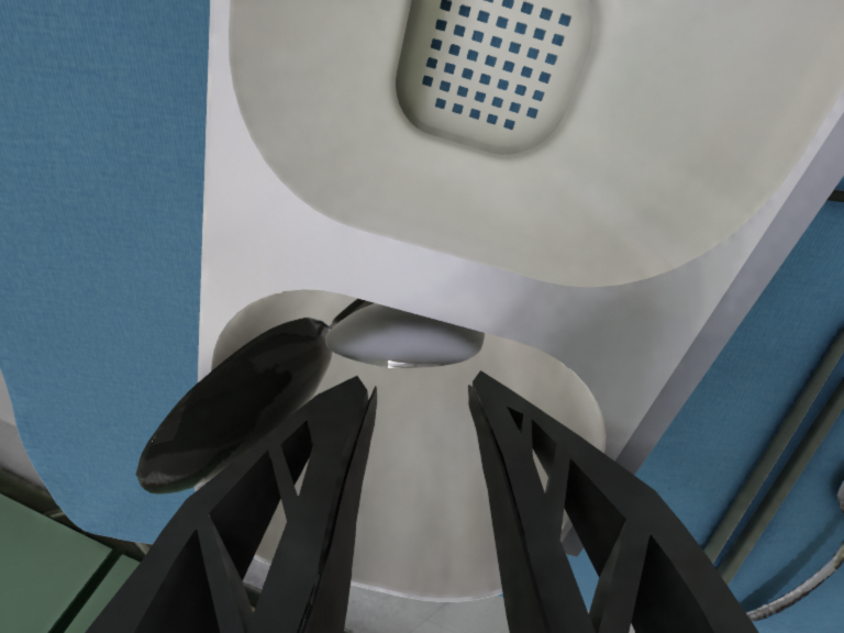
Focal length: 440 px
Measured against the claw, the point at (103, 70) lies left.
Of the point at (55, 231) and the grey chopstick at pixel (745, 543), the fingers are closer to the point at (55, 231).
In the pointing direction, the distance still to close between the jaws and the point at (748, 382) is 8.6 centimeters.
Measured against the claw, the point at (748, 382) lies right.
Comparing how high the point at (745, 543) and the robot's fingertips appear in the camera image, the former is lower.
